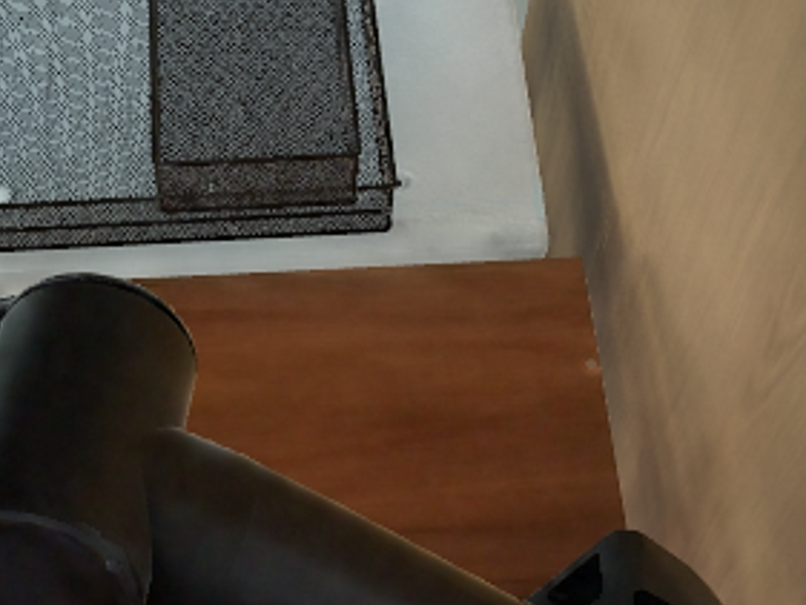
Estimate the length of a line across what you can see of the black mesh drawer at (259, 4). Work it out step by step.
Physical size ≈ 12.5 cm
Opposite edges: (149, 7), (346, 3)
Size in pixels = √((346 - 149)² + (7 - 3)²) = 197 px
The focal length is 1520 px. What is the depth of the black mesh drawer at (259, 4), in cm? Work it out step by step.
Depth = focal length · physical size / size in pixels = 1520 · 12.5 / 197 = 96.4 cm
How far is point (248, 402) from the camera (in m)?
0.812
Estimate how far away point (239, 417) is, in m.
0.808
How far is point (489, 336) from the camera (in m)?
0.829
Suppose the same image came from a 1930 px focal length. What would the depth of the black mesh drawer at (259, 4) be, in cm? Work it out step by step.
Depth = focal length · physical size / size in pixels = 1930 · 12.5 / 197 = 122.5 cm
